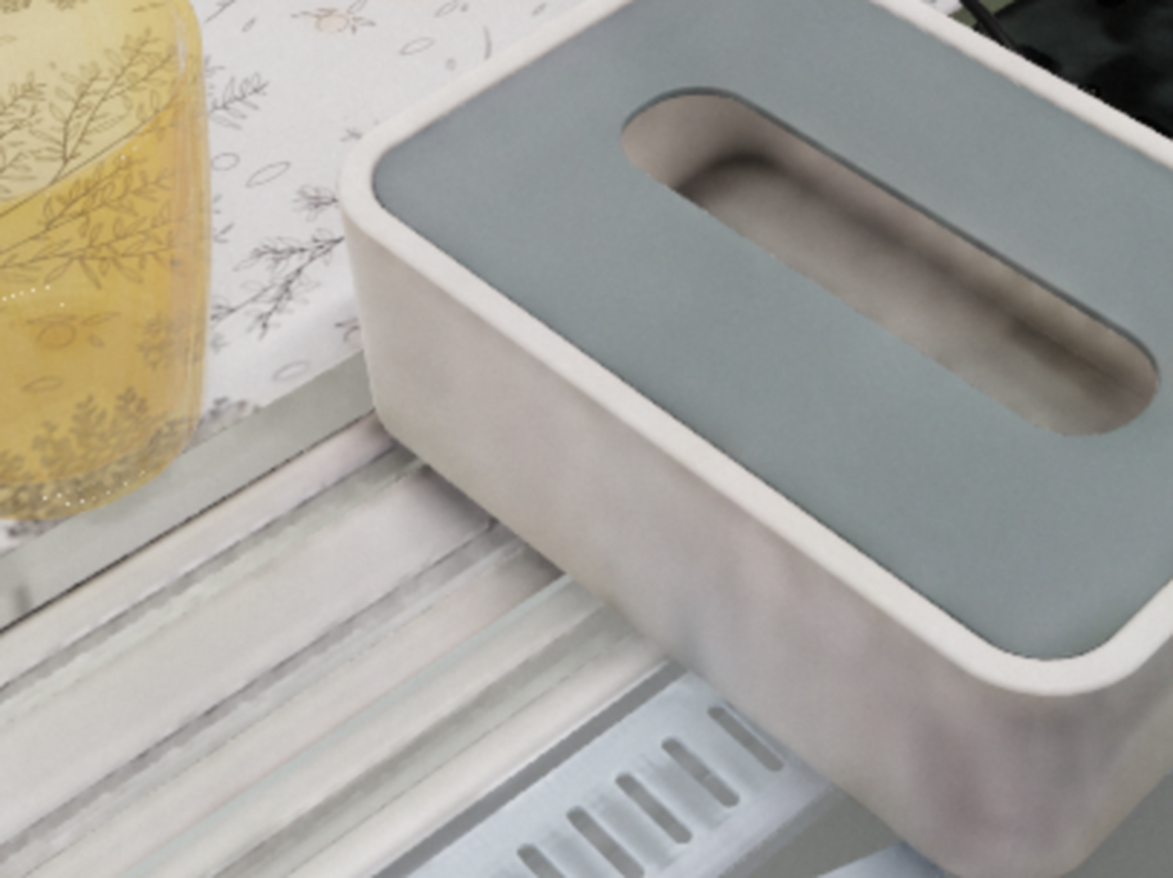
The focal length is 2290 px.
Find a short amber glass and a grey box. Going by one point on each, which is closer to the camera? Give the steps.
Short amber glass: at (44, 353), depth ≈ 41.0 cm
Grey box: at (1027, 815), depth ≈ 37.3 cm
Depths: 37.3 < 41.0
Closer to the camera: grey box
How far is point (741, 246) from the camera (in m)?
0.418
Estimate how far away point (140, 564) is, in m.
0.445
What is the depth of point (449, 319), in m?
0.414
